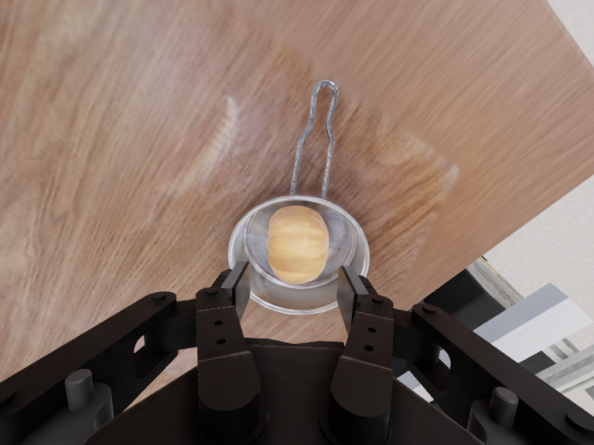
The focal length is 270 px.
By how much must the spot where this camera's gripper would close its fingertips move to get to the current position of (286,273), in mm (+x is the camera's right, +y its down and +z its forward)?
(-6, 3, 43)

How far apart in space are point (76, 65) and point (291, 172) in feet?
0.493

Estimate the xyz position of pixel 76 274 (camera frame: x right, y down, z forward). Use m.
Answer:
(-0.195, 0.046, 0.243)

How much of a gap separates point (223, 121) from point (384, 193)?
0.123 m

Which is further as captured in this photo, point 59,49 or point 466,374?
point 59,49

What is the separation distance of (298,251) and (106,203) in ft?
0.508

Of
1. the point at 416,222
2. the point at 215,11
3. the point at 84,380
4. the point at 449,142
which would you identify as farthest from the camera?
the point at 416,222

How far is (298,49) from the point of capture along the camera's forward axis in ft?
0.537

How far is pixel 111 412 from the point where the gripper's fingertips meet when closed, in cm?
9.5

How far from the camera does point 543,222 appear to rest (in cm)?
88.1

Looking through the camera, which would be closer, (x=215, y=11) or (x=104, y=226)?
(x=215, y=11)

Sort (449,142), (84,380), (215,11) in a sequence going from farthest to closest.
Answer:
(449,142)
(215,11)
(84,380)

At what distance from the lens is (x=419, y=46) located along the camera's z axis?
16.1 centimetres

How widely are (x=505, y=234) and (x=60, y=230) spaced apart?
13.92 inches

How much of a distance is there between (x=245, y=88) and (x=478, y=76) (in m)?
0.143

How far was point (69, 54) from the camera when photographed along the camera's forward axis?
16.9 cm

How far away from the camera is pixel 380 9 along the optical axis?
154 mm

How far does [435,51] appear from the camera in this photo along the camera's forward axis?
0.530 ft

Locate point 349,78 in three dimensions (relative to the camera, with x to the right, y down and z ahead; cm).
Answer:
(3.3, -8.9, 16.9)

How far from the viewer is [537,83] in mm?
167

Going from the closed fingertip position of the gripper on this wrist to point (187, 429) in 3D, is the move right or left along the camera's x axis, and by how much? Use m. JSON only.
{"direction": "left", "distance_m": 0.020}

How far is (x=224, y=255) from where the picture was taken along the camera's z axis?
0.750 ft

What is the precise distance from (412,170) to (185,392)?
0.184 meters

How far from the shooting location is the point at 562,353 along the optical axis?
0.286 metres

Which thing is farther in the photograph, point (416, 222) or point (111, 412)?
point (416, 222)

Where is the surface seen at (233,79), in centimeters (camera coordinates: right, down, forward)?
(-4.0, -9.0, 17.2)

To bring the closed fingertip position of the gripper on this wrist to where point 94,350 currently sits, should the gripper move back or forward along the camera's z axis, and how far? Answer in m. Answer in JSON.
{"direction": "back", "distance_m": 0.078}
